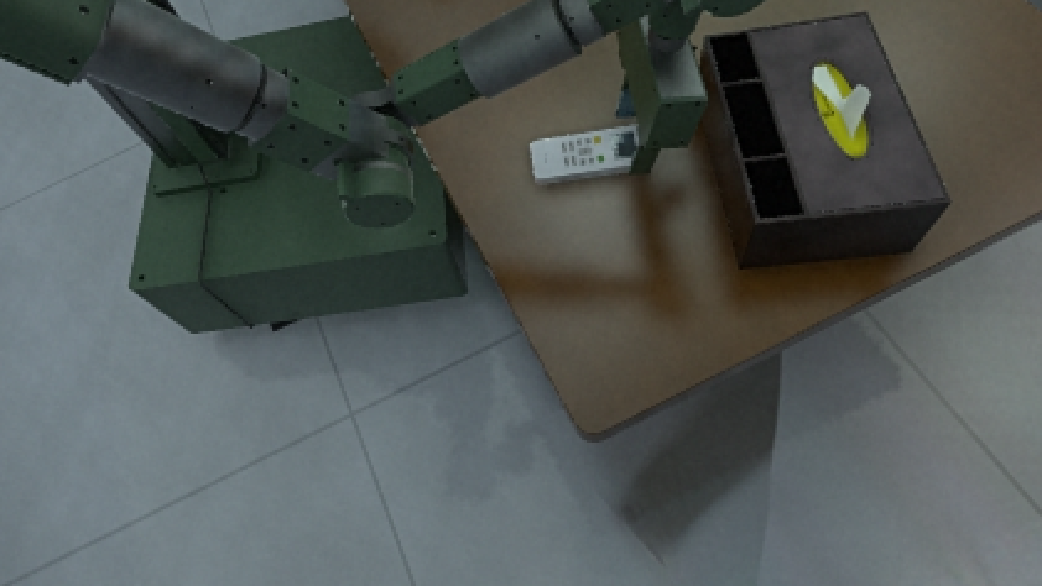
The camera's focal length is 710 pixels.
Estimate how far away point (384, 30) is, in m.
1.003
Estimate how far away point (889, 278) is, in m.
0.690
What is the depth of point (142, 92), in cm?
51.4
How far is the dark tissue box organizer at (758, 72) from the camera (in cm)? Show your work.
True span ≈ 25.1 cm
Opposite edges: (805, 20), (841, 259)
Apparent span = √((841 − 805)² + (259 − 20)²) = 242 px
Depth = focal length × true span ÷ apparent span = 710 × 25.1 ÷ 242 = 73.6 cm
